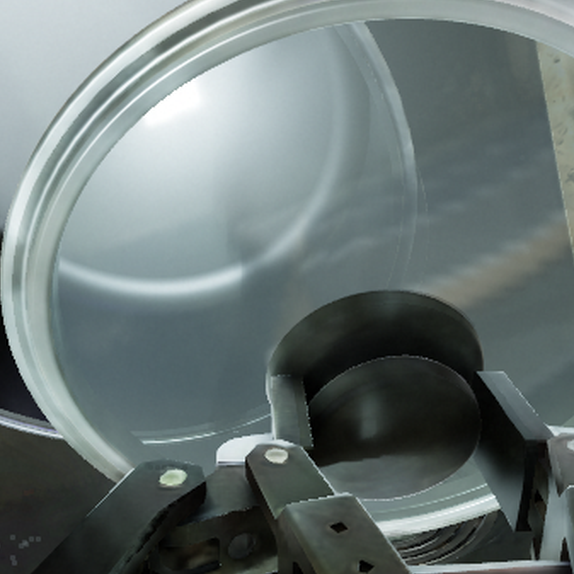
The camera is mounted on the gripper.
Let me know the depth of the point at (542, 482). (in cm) ~13.1 cm
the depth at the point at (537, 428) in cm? ~13.9 cm
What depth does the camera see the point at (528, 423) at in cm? ~14.1 cm
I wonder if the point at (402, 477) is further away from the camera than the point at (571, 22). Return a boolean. true
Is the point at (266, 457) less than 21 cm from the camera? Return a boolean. true
